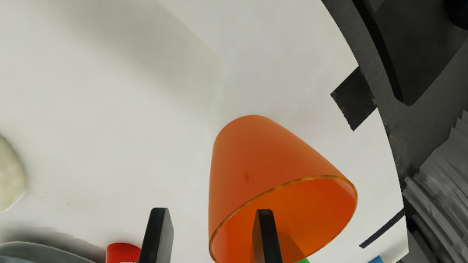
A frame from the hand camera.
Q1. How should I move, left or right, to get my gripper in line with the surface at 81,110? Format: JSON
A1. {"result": "left"}

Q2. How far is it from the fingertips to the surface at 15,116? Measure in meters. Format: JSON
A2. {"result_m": 0.155}

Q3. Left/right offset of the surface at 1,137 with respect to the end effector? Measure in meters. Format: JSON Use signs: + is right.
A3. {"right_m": -0.168}

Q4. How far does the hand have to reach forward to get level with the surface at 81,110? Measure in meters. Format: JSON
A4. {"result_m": 0.056}

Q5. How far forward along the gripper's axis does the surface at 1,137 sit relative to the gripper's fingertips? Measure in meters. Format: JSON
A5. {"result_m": 0.042}

